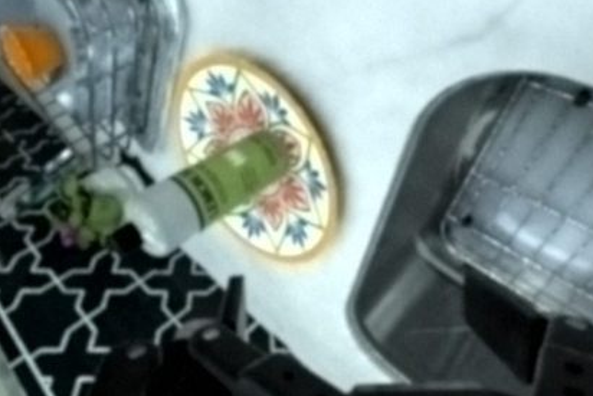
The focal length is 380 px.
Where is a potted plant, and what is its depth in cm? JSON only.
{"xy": [100, 199], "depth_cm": 64.8}
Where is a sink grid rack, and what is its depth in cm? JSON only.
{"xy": [582, 98], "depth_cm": 41.7}
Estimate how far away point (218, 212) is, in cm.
36.1
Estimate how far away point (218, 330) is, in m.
0.104
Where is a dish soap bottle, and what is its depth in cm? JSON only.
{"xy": [199, 186], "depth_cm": 34.9}
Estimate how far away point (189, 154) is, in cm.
55.3
